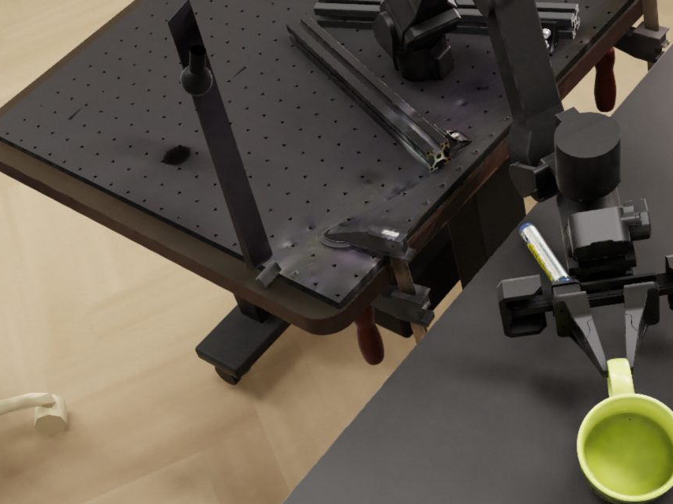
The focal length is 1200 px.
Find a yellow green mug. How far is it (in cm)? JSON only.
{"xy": [643, 431], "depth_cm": 104.5}
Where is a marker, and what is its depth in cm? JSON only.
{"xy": [532, 234], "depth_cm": 125.8}
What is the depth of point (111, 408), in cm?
227.1
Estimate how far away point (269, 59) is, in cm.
152.8
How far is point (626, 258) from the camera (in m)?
1.048
